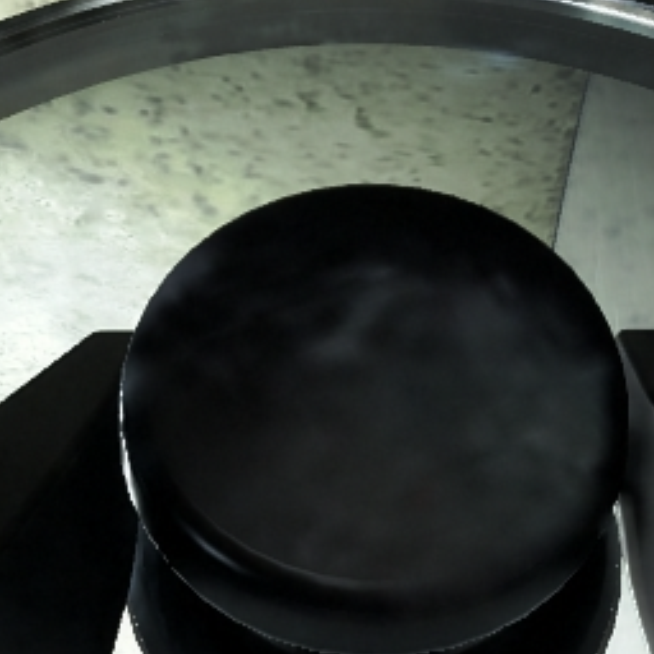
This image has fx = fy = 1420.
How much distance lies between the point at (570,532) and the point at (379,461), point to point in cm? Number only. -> 1.4
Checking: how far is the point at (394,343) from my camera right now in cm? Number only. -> 10.4
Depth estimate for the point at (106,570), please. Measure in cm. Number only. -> 10.8
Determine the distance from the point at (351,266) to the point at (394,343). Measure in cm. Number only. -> 0.8
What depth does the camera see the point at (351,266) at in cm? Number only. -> 10.9
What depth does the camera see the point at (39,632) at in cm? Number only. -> 9.4
